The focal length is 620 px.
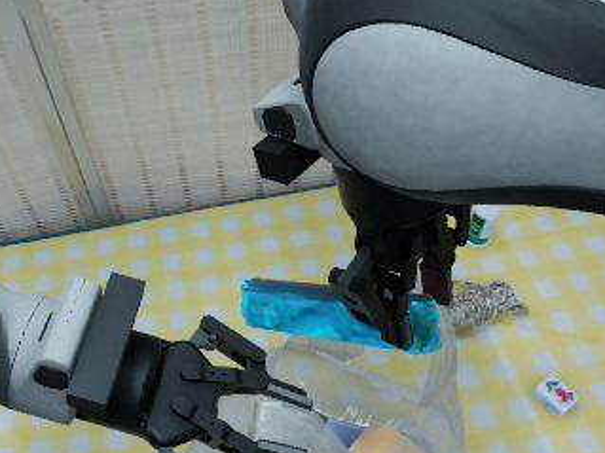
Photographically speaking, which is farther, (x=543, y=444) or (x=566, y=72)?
(x=543, y=444)

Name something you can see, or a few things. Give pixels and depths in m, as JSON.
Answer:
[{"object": "small block", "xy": [549, 395], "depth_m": 0.857}]

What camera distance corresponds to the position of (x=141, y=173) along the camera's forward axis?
1029 millimetres

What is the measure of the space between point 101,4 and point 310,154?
49.8cm

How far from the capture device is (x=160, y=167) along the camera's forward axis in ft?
3.363

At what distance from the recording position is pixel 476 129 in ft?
0.652

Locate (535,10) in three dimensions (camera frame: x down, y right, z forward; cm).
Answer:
(-5.8, 6.1, 18.1)

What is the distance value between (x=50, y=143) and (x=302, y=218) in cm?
43.0

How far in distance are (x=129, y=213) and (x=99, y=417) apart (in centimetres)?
72.8

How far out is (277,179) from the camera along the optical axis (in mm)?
420

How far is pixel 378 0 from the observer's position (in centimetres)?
19.5

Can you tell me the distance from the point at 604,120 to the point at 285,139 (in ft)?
0.820

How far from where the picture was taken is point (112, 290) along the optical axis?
0.404 meters

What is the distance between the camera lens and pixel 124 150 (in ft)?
3.220

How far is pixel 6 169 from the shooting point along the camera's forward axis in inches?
37.19

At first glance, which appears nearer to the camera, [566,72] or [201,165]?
[566,72]

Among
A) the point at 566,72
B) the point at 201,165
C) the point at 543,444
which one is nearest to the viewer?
the point at 566,72

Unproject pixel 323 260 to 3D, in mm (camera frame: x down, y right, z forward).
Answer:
(54, 28, 997)
